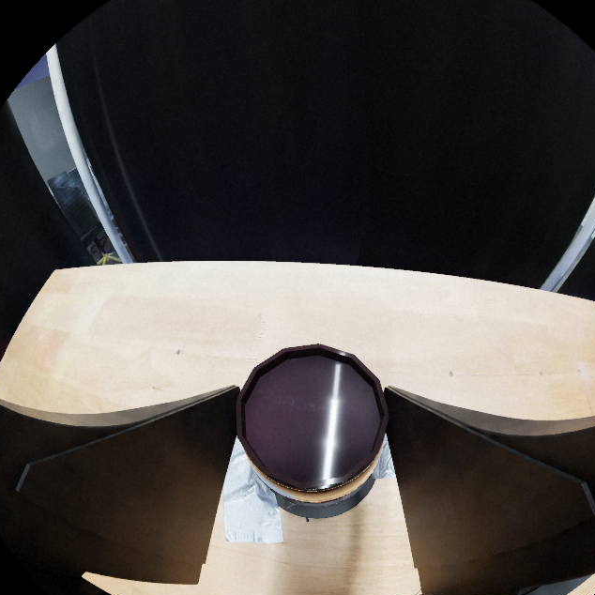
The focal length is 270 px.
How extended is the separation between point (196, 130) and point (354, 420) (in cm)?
56.4

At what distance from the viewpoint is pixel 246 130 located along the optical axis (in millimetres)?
432

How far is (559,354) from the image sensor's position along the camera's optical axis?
0.22 meters

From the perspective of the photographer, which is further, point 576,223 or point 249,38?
point 576,223

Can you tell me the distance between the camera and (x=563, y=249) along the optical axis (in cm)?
43.2

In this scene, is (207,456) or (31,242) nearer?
(207,456)

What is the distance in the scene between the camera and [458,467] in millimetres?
38

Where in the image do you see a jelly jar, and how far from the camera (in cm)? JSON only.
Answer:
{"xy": [296, 394], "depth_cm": 10.4}

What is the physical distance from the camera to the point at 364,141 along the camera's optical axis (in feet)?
1.31

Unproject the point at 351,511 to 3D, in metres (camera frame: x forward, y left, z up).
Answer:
(0.158, -0.039, -0.168)

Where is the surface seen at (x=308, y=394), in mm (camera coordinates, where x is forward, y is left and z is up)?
(104, -4, -40)

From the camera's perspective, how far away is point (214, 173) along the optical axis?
511 mm

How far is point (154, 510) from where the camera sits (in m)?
0.04

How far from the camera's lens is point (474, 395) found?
210mm

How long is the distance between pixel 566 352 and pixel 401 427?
362mm

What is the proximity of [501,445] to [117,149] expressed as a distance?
743mm

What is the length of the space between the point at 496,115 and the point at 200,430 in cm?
60.2

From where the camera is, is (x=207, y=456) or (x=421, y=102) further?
(x=421, y=102)
